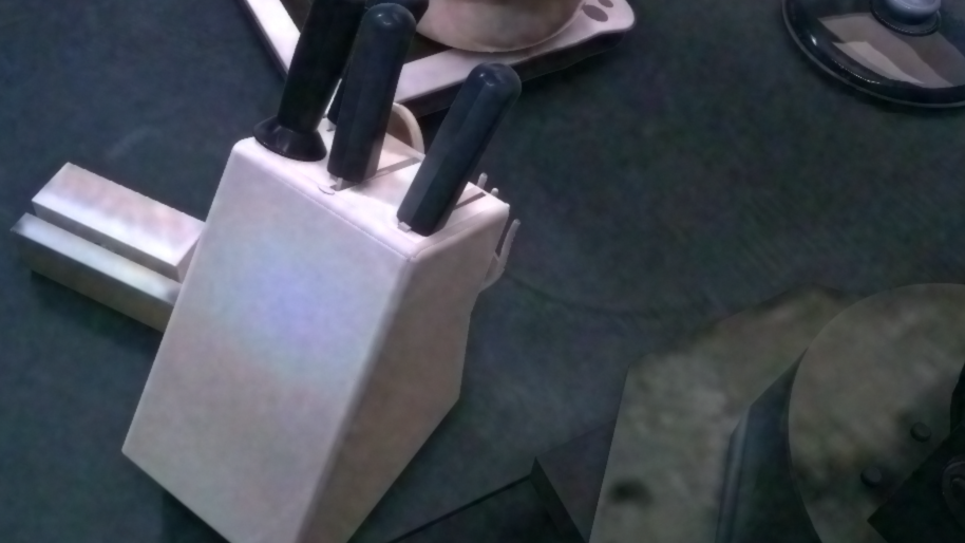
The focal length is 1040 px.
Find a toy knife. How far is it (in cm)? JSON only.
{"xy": [433, 202], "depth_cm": 28.9}
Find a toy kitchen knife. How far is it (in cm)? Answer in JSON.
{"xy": [360, 126], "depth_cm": 29.8}
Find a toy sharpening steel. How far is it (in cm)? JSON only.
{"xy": [311, 90], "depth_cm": 30.5}
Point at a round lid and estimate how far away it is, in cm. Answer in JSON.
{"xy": [854, 20], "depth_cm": 54.7}
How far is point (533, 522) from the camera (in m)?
0.38
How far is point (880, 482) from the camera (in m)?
0.28
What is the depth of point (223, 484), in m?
0.33
